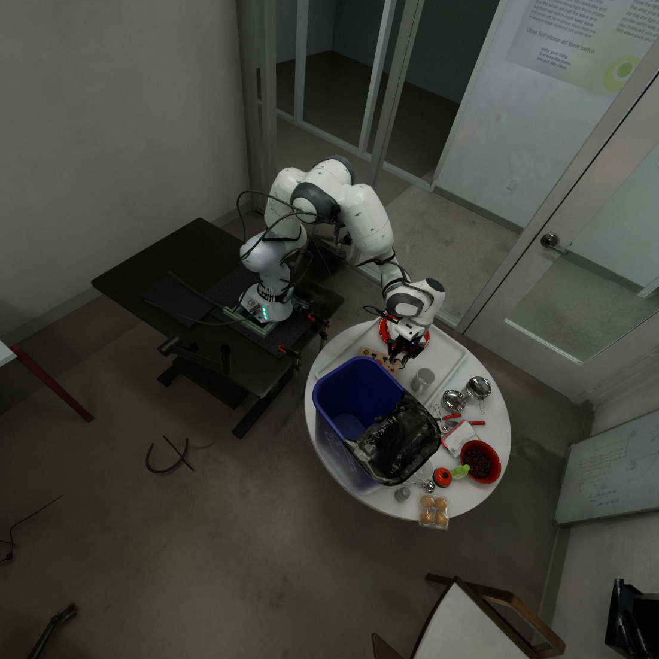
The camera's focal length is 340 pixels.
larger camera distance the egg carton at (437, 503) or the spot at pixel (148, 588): the spot at pixel (148, 588)
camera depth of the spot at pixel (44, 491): 5.7 feet
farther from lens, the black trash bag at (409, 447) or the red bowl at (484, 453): the red bowl
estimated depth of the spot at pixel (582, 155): 5.0 feet
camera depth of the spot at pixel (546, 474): 6.8 feet
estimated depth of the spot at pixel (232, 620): 5.0 feet
